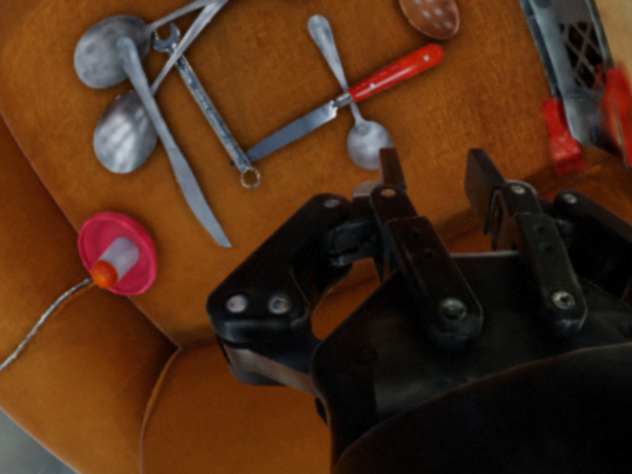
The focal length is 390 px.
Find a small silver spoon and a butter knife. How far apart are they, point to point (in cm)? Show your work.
Small silver spoon: at (367, 134), depth ≈ 32.8 cm
Butter knife: at (132, 67), depth ≈ 28.2 cm
Offset in the image plane ≈ 20.9 cm
Depth offset = 32.8 − 28.2 = 4.6 cm
Total distance = √(offset in the image plane² + depth offset²) = √(20.9² + 4.6²) = 21.4 cm
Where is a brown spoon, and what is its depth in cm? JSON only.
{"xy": [432, 2], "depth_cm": 29.0}
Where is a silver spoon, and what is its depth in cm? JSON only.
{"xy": [115, 132], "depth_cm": 31.8}
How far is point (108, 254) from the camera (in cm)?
33.1
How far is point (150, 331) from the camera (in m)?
0.43
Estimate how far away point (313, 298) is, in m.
0.11
